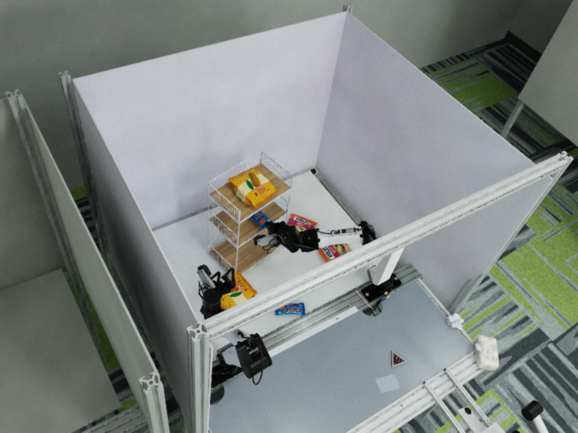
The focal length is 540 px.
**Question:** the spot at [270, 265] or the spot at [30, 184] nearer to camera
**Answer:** The spot at [30, 184].

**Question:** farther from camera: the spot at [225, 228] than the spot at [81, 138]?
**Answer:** Yep.

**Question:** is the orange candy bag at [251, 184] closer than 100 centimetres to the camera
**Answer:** Nope.

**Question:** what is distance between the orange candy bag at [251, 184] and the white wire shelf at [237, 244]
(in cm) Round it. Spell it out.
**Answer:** Twenty-six centimetres.

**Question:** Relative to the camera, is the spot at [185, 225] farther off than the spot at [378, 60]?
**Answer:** Yep.

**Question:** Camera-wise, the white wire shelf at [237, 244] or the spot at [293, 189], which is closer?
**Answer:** The white wire shelf at [237, 244].

